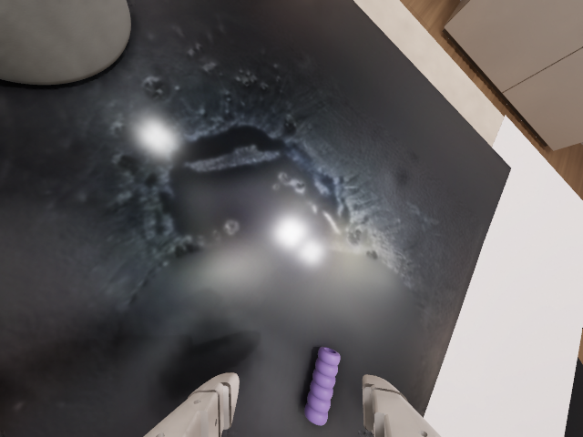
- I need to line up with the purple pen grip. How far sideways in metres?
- Right: 0.020 m
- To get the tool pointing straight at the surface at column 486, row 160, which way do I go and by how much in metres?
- Right: 0.201 m / up: 0.115 m
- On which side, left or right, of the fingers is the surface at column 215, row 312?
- Left
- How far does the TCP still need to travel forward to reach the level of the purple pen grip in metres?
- 0.055 m
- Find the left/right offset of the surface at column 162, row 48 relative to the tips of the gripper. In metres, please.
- Left: 0.078 m
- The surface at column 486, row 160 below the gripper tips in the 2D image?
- No
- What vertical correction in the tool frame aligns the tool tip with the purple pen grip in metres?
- Down: 0.051 m
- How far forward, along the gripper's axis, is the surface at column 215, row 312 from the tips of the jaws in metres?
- 0.055 m
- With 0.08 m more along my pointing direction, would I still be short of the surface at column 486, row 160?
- Yes
